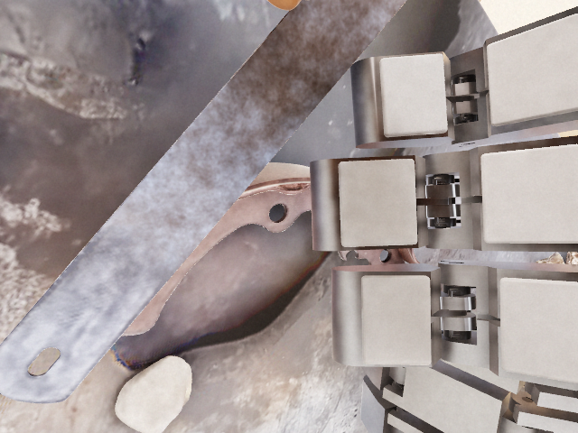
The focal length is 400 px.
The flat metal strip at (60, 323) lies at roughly 0.12 m from the camera.
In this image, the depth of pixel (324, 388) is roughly 0.30 m.
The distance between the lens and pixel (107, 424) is 0.23 m.
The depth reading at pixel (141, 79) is 0.18 m.
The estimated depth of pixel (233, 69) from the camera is 0.20 m.
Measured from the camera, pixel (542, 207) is 0.11 m away.
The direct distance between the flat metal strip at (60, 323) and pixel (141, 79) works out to 0.11 m.
